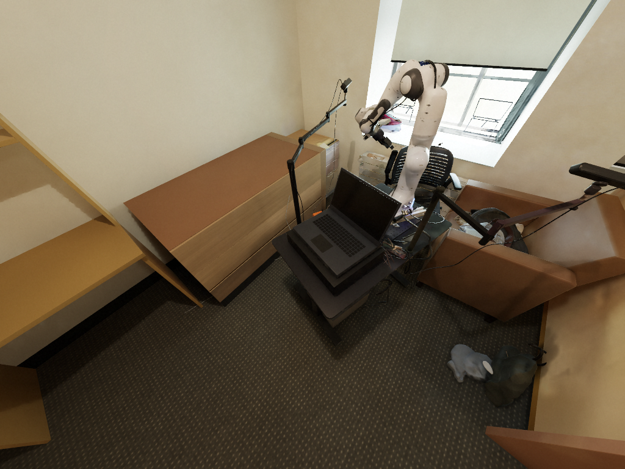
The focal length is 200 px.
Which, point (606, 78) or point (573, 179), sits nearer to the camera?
point (606, 78)

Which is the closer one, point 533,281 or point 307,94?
point 533,281

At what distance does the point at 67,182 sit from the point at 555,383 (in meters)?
2.711

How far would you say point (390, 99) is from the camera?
1036 mm

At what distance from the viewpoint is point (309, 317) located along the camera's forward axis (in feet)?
5.391

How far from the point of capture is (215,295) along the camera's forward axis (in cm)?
157.1

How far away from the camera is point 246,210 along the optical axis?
1424 millimetres

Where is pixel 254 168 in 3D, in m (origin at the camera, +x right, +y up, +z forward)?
(-0.494, 0.562, 1.685)

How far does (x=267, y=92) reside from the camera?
1.964 m

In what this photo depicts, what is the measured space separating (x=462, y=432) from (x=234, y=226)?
1907 mm

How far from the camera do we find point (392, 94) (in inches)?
40.09

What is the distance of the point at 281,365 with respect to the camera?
1.427 meters

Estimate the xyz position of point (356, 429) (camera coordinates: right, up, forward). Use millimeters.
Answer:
(268, -1180, 1192)

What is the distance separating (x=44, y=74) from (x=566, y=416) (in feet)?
9.586

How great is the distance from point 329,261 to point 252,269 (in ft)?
3.465

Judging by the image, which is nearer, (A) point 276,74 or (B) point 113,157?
(B) point 113,157

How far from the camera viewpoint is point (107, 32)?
3.540 ft
